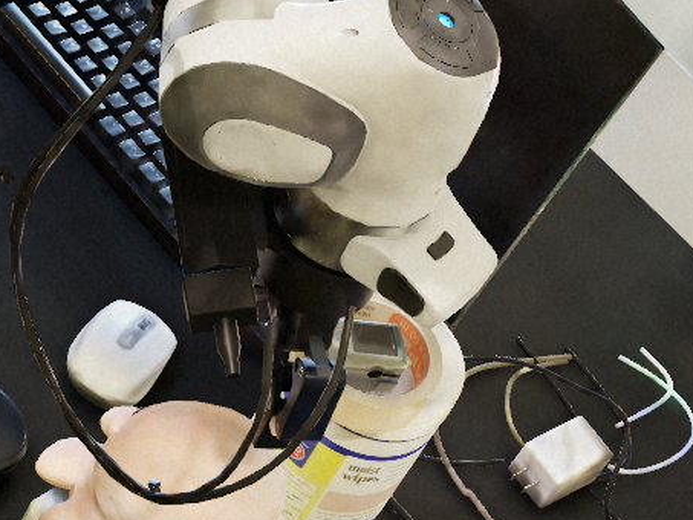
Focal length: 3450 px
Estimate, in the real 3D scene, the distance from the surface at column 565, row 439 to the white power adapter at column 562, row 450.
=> about 1 cm
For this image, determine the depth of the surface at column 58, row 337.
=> about 244 cm
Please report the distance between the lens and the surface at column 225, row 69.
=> about 183 cm
